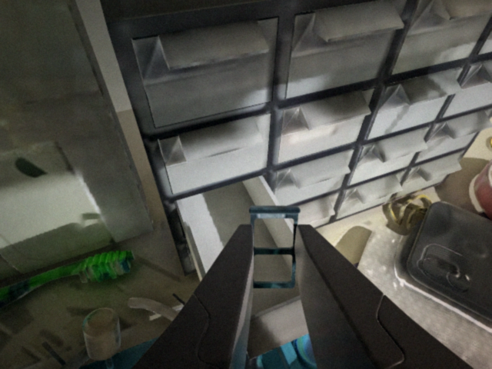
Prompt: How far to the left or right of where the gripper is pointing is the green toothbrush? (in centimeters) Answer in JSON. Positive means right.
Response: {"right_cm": -9.8}

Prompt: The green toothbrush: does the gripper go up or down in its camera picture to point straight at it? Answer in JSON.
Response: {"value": "down"}

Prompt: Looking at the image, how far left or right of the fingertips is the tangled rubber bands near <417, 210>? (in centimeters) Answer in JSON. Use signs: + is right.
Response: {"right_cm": 11.4}

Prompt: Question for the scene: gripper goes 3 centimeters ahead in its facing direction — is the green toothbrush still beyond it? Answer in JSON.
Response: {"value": true}

